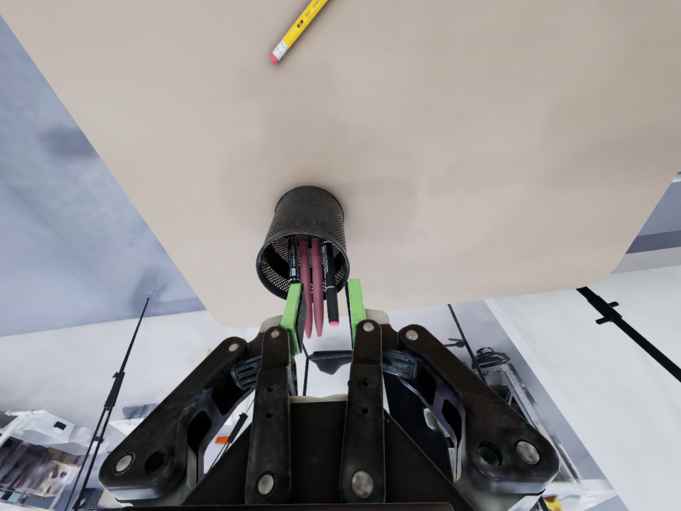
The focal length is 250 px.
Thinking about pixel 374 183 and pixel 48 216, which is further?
pixel 48 216

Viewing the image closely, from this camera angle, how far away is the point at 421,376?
0.118m

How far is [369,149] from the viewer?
249mm

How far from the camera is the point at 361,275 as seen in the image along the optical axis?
0.353m

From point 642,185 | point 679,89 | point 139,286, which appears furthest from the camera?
point 139,286

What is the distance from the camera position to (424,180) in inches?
10.73

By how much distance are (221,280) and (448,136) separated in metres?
0.334

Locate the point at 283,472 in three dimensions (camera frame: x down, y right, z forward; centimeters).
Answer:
(5.9, -1.6, 6.8)

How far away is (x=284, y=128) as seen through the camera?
23.2 cm

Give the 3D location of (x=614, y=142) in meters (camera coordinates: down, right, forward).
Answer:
(-0.114, 0.272, 0.261)

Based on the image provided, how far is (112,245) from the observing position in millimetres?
1318

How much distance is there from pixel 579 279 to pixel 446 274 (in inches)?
7.62

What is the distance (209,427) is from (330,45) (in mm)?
267

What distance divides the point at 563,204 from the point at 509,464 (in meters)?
0.333

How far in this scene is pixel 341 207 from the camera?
0.283m

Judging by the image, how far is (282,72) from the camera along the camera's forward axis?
0.675 ft

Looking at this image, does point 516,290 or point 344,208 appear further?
point 516,290
